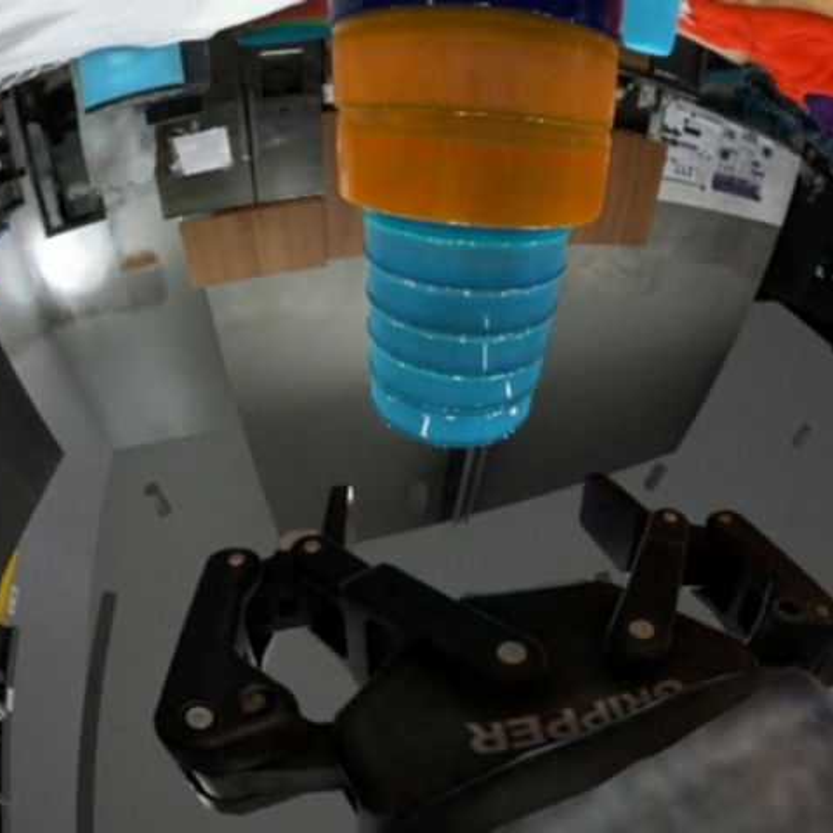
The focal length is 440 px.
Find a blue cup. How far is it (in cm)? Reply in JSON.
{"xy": [457, 431], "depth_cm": 16.5}
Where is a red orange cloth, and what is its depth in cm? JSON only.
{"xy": [693, 19], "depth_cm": 31.2}
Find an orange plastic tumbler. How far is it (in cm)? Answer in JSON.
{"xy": [530, 195], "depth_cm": 9.5}
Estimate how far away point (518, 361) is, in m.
0.146
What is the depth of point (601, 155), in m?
0.096
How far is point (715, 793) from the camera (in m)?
0.018
